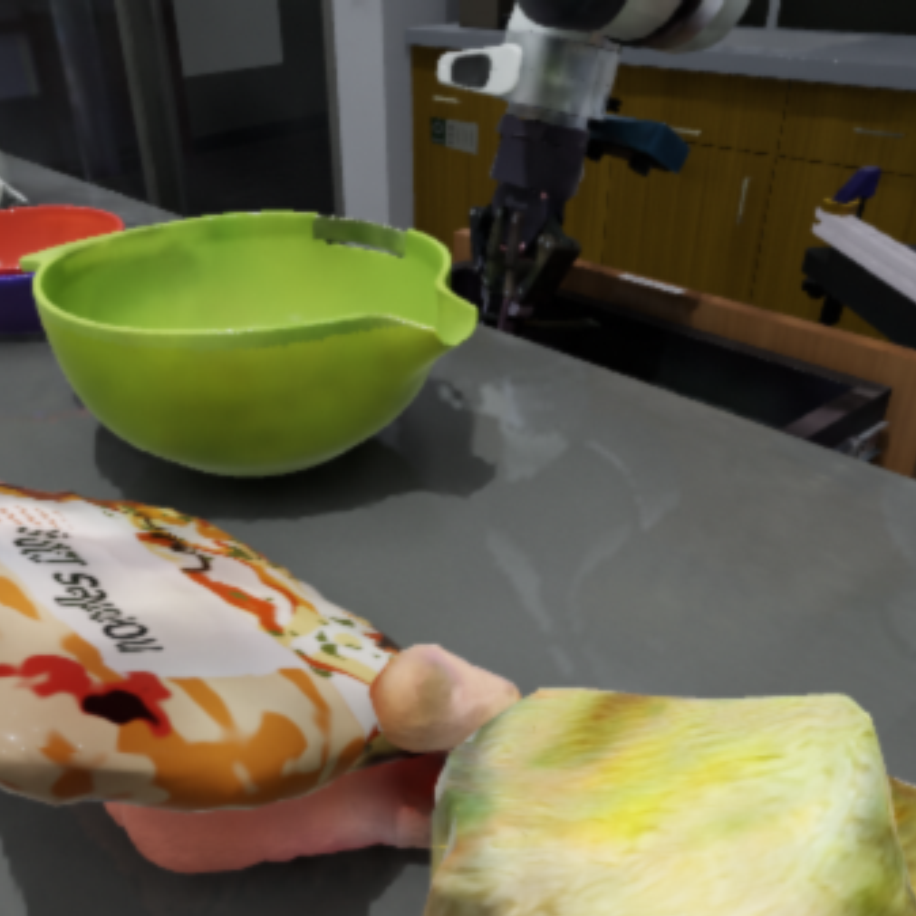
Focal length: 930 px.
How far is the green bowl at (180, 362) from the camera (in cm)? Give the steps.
True size ≈ 17.3 cm
Edges: (65, 374), (475, 306)
Apparent size = sqrt((475 - 65)^2 + (374 - 306)^2) = 416 px
Depth = focal length * true size / apparent size = 930 * 17.3 / 416 = 38.7 cm
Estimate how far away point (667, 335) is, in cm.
79.8
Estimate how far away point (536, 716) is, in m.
0.20
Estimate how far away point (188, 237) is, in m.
0.50
